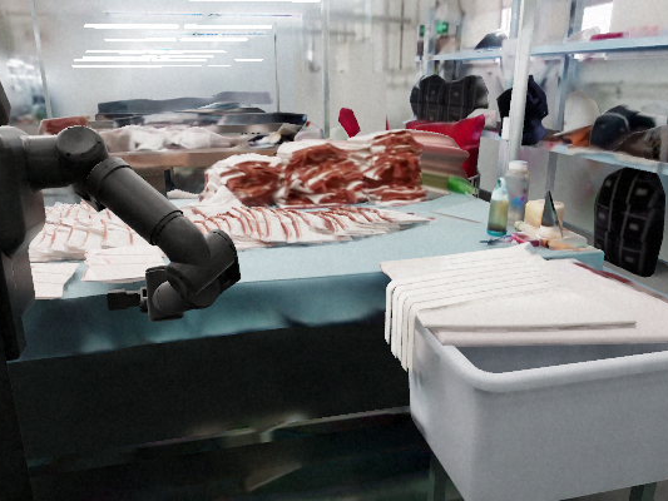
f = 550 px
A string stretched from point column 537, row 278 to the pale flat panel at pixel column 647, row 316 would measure 0.3 m.
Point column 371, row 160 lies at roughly 2.6 m from the camera.
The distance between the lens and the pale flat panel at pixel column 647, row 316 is 1.4 m.
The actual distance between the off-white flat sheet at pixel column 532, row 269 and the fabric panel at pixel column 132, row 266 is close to 1.2 m.
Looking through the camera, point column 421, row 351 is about 1.6 m away.
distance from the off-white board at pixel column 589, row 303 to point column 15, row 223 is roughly 1.3 m
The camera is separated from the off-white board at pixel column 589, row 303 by 1.5 m.
